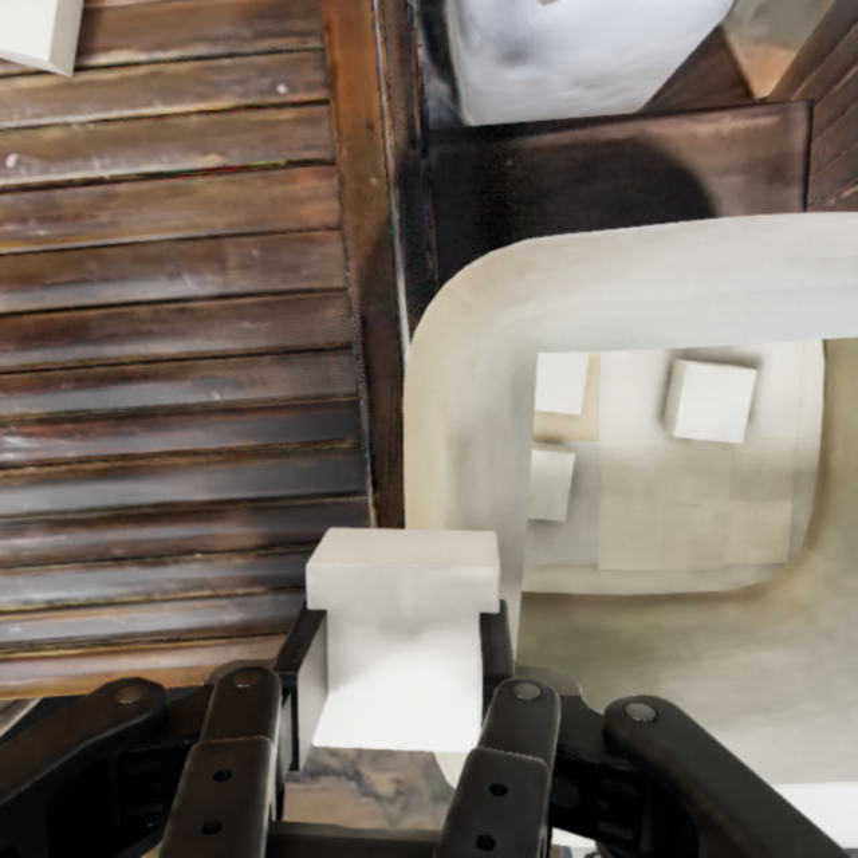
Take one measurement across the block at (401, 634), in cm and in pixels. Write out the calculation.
Actual size ~ 5.2 cm
Edge pixels: (398, 749), (404, 529)
Size in pixels = sqrt((404 - 398)**2 + (749 - 529)**2) = 220 px
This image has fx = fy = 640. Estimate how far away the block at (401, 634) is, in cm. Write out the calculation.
Depth = focal length * actual size / size in pixels = 640 * 5.2 / 220 = 15.1 cm
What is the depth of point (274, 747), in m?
0.10
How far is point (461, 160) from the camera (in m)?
0.57
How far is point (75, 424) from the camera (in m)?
0.43
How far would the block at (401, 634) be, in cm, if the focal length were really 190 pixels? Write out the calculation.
Depth = focal length * actual size / size in pixels = 190 * 5.2 / 220 = 4.5 cm
